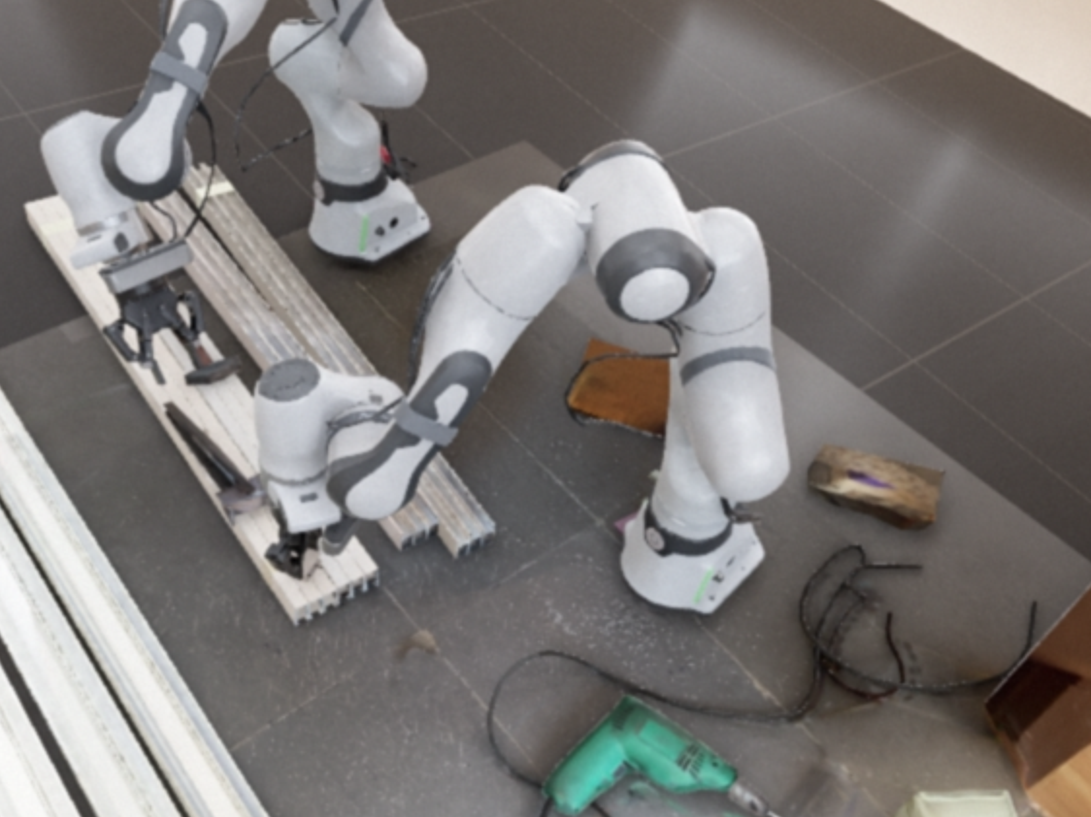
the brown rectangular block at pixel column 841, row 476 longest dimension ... 0.2 metres
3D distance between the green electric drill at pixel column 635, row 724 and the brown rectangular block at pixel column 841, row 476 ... 0.6 metres
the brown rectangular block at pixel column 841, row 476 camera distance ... 1.8 metres
